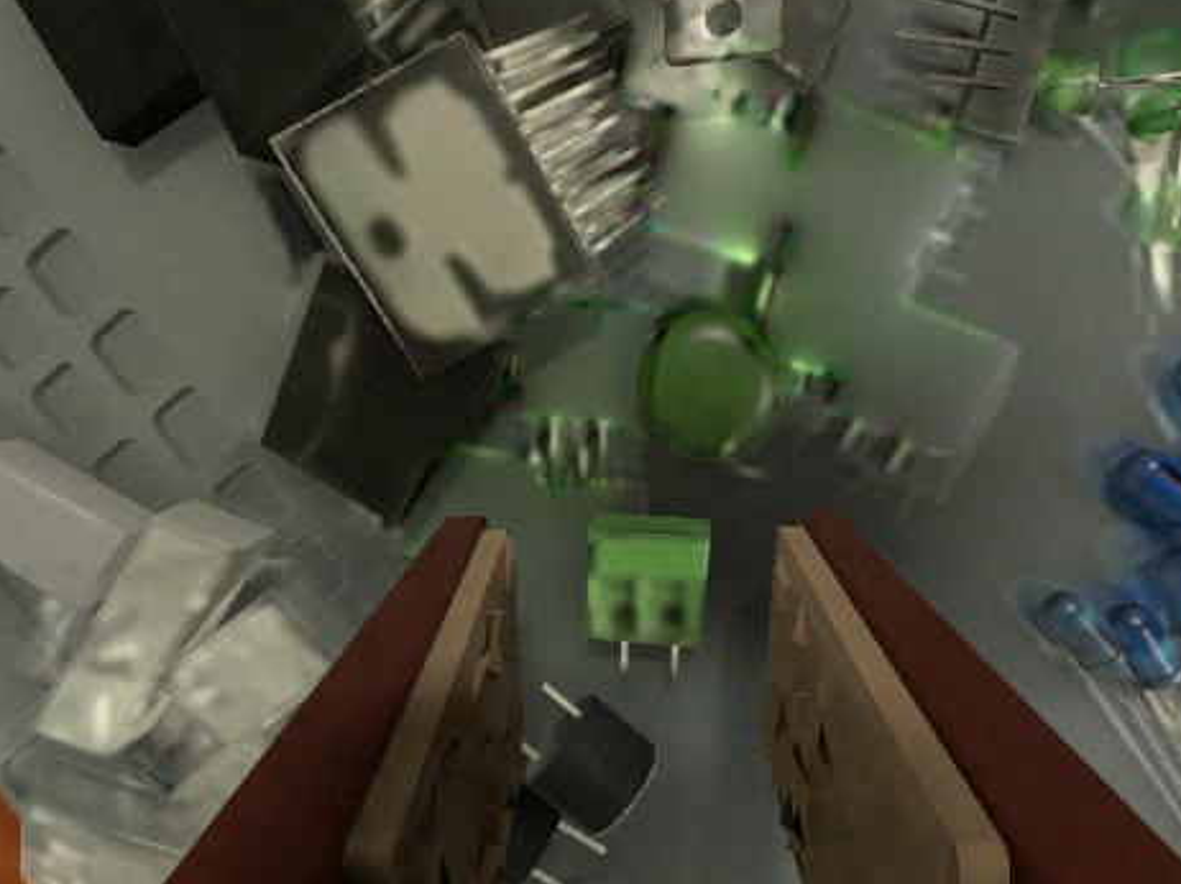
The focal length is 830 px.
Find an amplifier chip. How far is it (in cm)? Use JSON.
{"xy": [458, 238], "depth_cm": 7.6}
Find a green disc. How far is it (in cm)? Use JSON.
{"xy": [681, 384], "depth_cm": 8.0}
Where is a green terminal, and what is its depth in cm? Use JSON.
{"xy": [637, 571], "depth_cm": 8.3}
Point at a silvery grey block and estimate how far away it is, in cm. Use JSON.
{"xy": [141, 634], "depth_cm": 9.0}
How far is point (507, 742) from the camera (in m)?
0.06
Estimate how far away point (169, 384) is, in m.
0.09
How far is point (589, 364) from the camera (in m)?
0.09
